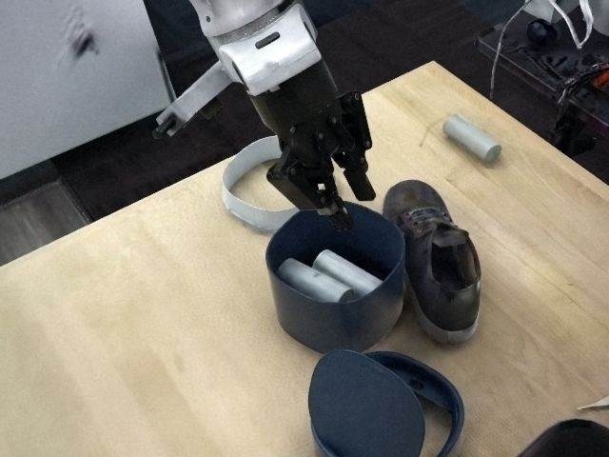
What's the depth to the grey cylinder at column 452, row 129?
about 108.2 cm
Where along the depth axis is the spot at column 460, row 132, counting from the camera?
about 107.4 cm
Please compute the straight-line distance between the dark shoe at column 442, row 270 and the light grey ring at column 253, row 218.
about 23.6 cm
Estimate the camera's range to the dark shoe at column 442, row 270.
about 92.1 cm
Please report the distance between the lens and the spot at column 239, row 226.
about 102.0 cm
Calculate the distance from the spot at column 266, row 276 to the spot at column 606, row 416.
about 39.1 cm
